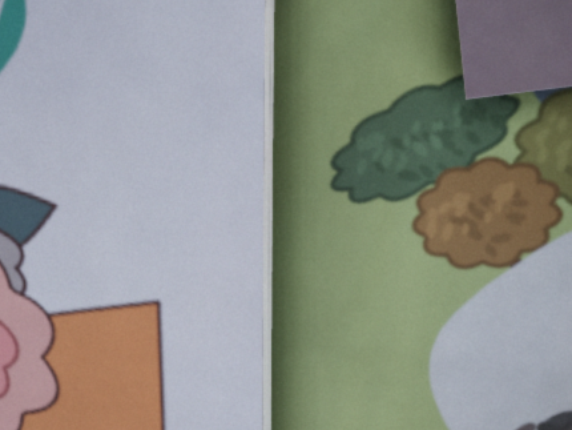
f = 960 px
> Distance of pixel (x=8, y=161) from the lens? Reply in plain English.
Roughly 14.1cm from the viewpoint.
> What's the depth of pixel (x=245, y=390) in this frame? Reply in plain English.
It's 13.9cm away.
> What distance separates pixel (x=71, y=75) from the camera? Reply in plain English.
I'd estimate 13.3cm.
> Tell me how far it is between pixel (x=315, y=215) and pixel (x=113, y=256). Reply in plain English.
About 3.1cm, straight-line.
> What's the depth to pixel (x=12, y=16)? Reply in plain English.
The depth is 13.3cm.
